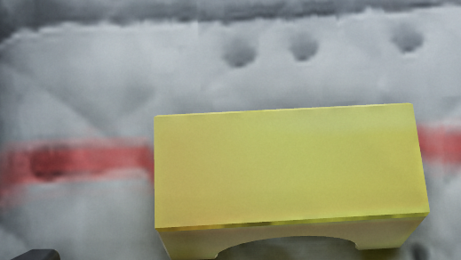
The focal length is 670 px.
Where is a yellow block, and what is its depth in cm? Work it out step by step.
Location: (377, 203)
Edges: (154, 188), (423, 175)
Apparent span = √((423 - 154)² + (188 - 175)²) = 269 px
True span ≈ 5.8 cm
Distance from the camera = focal length · true span / apparent span = 670 · 5.8 / 269 = 14.4 cm
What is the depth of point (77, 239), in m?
0.170
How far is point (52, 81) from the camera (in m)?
0.186
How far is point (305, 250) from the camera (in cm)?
17.1
